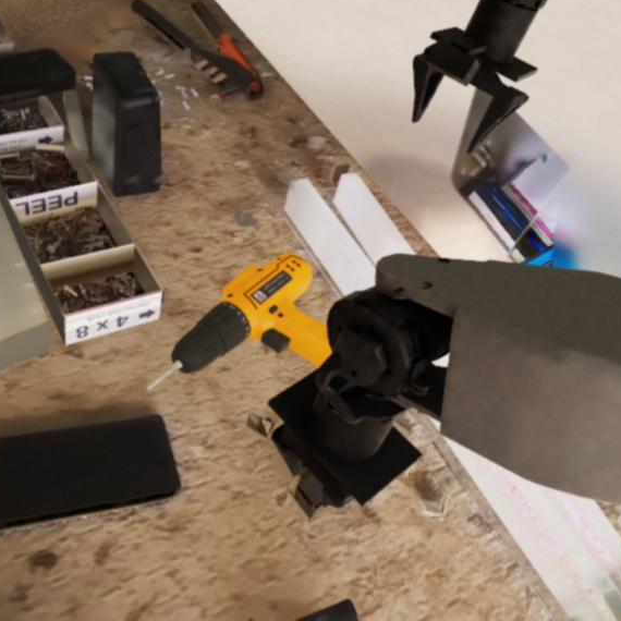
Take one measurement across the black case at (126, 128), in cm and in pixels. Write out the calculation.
True size ≈ 16.0 cm
Edge pixels: (126, 51), (126, 195)
Apparent size = 195 − 51 = 144 px
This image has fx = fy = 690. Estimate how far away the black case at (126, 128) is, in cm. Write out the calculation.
Depth = focal length × true size ÷ apparent size = 690 × 16.0 ÷ 144 = 76.7 cm
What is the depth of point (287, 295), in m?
0.698
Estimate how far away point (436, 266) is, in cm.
39.4
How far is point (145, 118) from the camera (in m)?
0.738
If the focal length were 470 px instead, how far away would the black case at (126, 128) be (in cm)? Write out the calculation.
Depth = focal length × true size ÷ apparent size = 470 × 16.0 ÷ 144 = 52.2 cm
